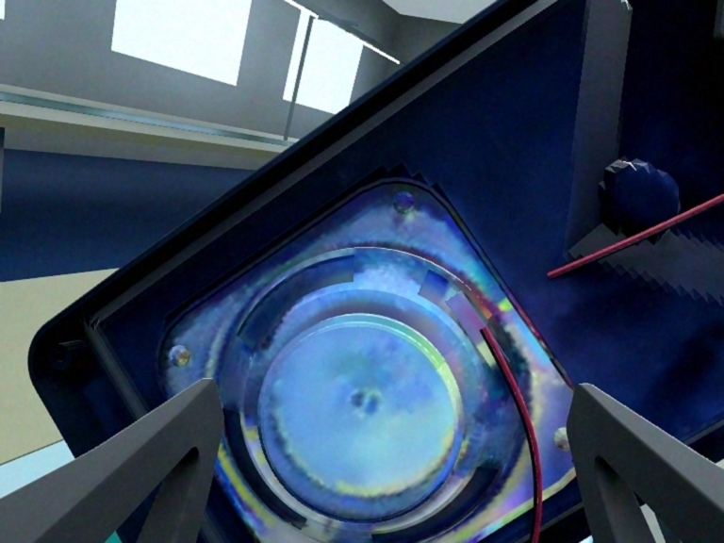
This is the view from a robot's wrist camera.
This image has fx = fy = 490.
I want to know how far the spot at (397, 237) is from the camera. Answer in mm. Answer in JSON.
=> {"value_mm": 140}
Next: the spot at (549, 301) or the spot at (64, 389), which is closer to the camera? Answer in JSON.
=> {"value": "spot at (549, 301)"}
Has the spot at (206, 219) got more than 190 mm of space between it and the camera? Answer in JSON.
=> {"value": false}
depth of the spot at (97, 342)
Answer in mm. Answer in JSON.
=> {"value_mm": 156}
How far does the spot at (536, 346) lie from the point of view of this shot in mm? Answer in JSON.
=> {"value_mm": 136}
